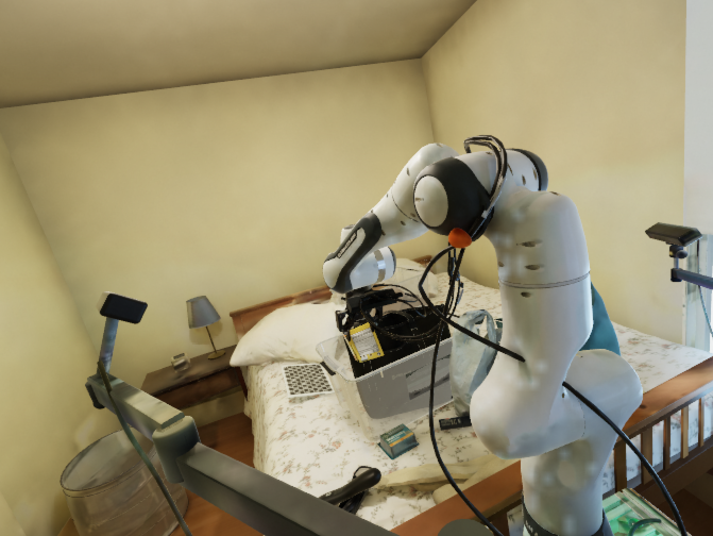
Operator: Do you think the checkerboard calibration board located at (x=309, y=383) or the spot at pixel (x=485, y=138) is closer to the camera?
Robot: The spot at pixel (x=485, y=138).
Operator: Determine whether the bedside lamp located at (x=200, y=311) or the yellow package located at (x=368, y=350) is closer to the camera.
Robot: The yellow package.
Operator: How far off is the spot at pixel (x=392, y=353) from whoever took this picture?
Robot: 1.21m.
